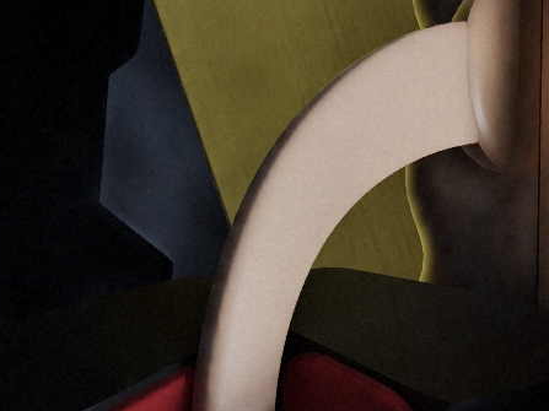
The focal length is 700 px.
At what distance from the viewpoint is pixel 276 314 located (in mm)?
112

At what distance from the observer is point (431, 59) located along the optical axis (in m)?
0.14

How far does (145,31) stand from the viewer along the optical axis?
41.60 inches

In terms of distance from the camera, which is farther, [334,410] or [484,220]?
[484,220]

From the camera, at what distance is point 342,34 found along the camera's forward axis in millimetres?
321

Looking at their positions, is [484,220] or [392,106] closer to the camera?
[392,106]

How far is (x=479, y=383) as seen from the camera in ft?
0.34

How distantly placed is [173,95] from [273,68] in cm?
75.9

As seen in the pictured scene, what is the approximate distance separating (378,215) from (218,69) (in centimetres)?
10.0

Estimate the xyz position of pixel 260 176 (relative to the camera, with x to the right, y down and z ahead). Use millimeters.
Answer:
(-2, -5, 115)

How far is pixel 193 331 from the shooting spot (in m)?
0.12

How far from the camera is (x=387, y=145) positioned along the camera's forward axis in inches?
5.05

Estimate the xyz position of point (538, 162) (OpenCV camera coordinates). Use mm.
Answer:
(53, -9, 139)

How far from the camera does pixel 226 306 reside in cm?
10.8

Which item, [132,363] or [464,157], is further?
[464,157]

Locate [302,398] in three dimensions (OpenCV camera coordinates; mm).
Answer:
(5, 33, 119)

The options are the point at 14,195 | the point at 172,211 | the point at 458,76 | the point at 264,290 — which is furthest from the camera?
the point at 172,211

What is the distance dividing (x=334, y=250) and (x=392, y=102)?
0.20 meters

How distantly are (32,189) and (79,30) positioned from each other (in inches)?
12.25

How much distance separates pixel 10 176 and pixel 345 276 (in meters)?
0.56

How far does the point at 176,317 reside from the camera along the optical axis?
125 mm

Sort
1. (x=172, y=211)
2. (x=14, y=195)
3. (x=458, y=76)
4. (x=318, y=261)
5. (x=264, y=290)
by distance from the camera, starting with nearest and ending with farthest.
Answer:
(x=264, y=290) < (x=458, y=76) < (x=318, y=261) < (x=14, y=195) < (x=172, y=211)

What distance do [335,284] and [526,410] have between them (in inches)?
1.68
